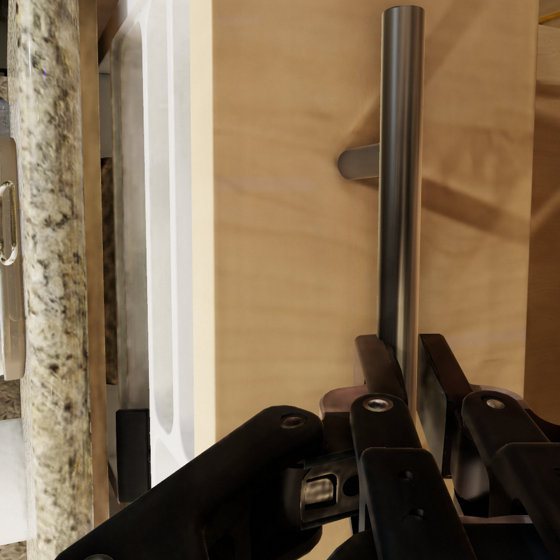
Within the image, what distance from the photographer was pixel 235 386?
17.4 cm

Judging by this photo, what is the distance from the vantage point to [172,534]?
90 millimetres

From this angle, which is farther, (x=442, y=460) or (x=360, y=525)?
(x=442, y=460)

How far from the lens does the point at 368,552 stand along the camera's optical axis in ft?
0.292

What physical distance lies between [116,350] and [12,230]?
13.0cm

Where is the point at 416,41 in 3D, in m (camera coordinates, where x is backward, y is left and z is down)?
(-0.153, -0.034, -0.059)

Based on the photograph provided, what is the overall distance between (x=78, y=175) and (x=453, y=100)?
0.904 feet

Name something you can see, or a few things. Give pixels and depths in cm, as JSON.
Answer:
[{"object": "rectangular container lid", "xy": [7, 191], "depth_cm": 46.7}]

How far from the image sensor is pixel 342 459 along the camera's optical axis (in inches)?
4.66

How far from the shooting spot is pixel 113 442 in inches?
23.86

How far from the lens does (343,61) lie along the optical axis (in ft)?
0.588

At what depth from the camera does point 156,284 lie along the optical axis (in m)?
0.405

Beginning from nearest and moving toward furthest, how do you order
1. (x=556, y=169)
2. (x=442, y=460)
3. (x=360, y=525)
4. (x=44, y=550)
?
1. (x=360, y=525)
2. (x=442, y=460)
3. (x=44, y=550)
4. (x=556, y=169)

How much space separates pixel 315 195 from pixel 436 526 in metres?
0.112

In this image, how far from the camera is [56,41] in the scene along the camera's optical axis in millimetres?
382

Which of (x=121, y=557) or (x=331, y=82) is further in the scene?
(x=331, y=82)

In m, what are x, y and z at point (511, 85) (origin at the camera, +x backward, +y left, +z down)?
(-0.206, -0.078, -0.065)
